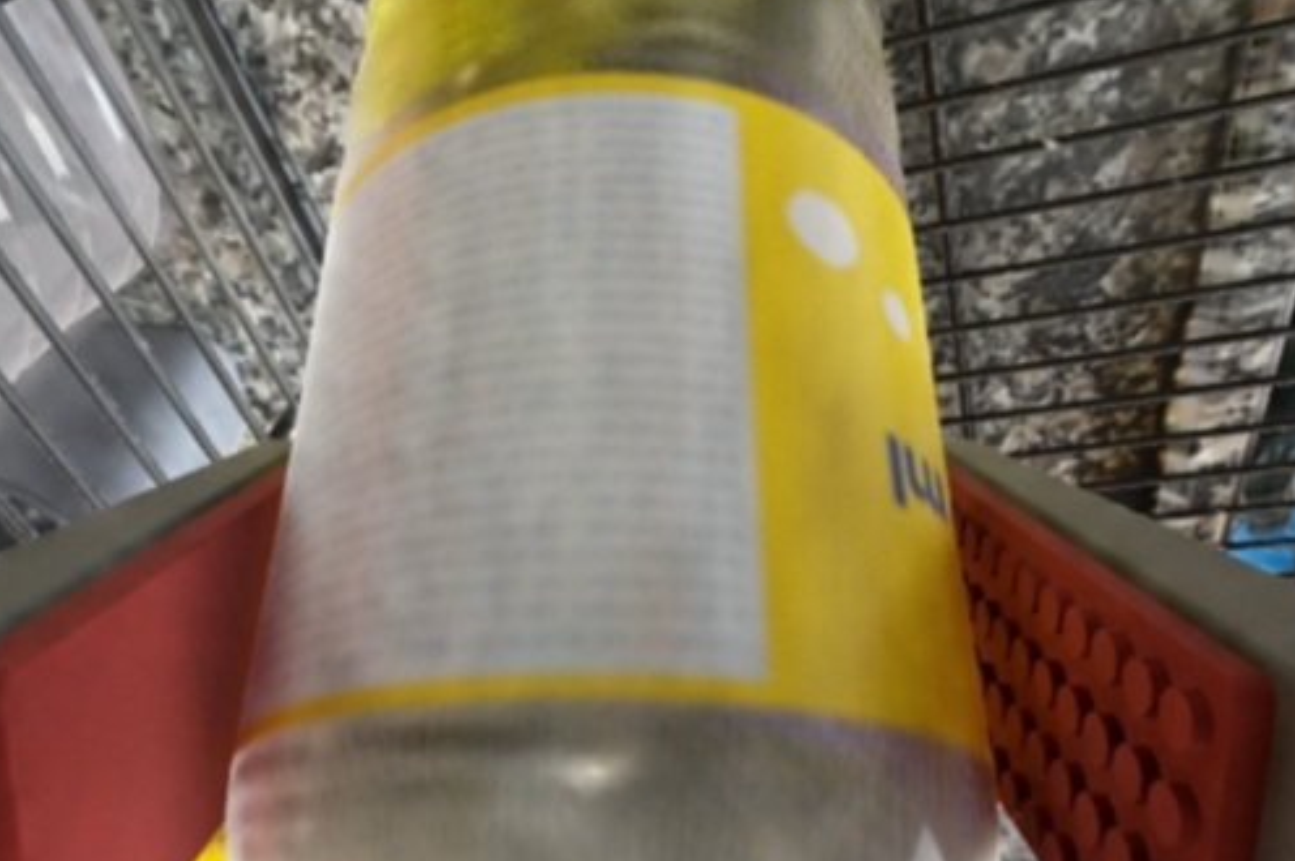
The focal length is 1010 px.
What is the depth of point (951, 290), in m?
0.337
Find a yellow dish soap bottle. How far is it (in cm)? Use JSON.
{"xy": [604, 781], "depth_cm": 5.5}
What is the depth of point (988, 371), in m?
0.355
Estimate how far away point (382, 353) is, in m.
0.074
